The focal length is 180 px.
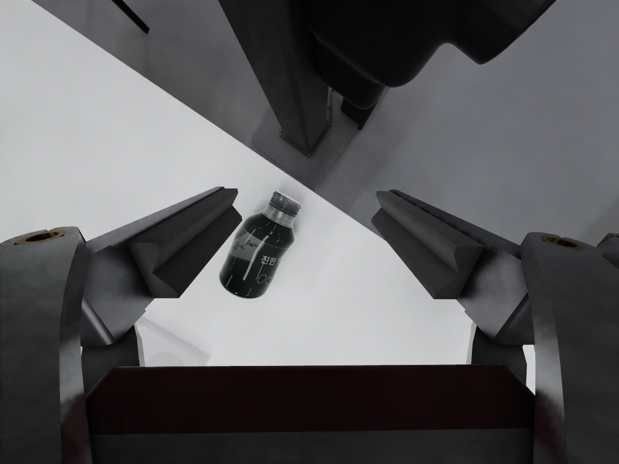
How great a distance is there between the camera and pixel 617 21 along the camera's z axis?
0.843 m

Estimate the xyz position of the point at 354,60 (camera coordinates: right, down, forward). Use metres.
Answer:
(0.078, -0.299, 0.316)

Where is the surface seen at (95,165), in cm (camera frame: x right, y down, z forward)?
(-30.7, -9.6, 26.1)

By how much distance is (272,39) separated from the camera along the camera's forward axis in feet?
1.013

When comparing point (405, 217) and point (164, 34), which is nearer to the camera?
point (405, 217)

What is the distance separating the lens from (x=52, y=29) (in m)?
0.236

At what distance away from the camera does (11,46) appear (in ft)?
0.793

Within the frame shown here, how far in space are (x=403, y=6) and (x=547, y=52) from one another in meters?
1.375

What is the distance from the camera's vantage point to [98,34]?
949 millimetres

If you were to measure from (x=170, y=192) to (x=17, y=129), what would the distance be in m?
0.233

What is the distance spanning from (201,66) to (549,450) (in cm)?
141.3

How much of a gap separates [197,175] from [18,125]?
26.5 cm

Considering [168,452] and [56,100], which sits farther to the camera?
[56,100]

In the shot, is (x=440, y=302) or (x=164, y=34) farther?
(x=164, y=34)

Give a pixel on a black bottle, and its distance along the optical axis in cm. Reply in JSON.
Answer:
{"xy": [253, 274], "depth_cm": 20.7}

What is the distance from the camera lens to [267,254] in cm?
20.6

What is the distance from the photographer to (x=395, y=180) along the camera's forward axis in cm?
99.5

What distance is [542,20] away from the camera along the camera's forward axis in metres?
0.855
